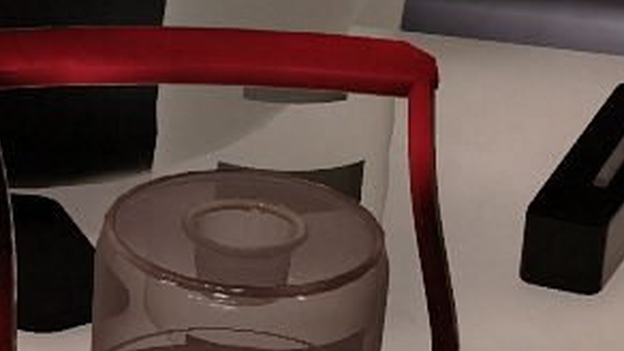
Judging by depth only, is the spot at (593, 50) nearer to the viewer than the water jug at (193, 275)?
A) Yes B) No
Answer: B
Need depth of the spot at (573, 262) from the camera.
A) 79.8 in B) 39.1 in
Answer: B
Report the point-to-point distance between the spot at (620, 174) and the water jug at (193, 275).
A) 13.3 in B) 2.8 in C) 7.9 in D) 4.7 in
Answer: A
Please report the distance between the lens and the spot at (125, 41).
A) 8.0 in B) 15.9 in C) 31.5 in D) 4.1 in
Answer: C
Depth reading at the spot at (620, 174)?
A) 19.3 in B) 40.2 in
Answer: B
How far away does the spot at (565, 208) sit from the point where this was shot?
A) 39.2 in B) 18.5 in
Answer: A
